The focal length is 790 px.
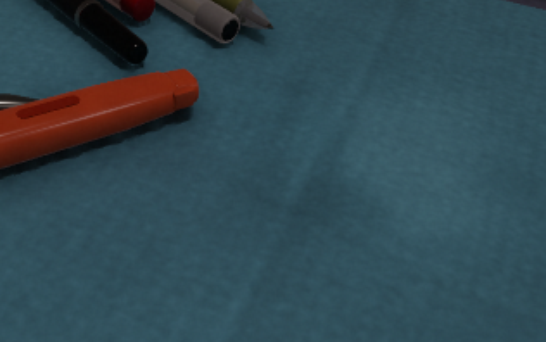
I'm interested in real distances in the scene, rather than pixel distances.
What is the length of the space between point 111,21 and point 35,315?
11.1 centimetres

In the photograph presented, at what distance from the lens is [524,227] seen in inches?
8.45

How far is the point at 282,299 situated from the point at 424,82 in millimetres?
107

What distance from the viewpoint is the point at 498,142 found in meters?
0.241

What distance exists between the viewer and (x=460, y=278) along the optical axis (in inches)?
7.78

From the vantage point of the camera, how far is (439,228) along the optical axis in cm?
21.0

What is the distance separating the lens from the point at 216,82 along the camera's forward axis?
0.247m

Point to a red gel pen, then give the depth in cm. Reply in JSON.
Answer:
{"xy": [126, 0], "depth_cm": 26.2}

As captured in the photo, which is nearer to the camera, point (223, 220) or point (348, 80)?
point (223, 220)

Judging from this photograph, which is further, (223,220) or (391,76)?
(391,76)

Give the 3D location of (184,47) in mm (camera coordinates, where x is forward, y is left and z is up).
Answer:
(260, 30, 41)

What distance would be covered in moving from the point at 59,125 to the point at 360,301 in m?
0.090

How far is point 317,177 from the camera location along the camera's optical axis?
0.219 m

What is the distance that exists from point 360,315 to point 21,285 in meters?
0.079

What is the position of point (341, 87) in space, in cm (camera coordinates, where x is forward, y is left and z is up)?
(25.3, -2.1, 2.7)

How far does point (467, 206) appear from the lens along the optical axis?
0.715 ft

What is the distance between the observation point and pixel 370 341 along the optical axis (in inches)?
7.06

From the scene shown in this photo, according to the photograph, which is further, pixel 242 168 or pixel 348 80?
pixel 348 80
